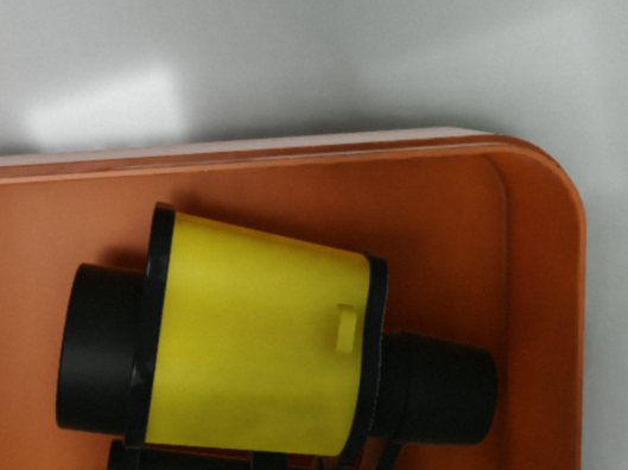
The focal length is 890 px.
(1) distance camera point (360, 372)
Solution: 229 mm
(2) distance camera point (245, 178)
Solution: 261 mm
(3) distance camera point (336, 52)
Solution: 261 mm
(4) distance camera point (433, 7)
Solution: 262 mm
(5) distance camera point (436, 38)
Solution: 264 mm
(6) distance camera point (412, 294)
Solution: 271 mm
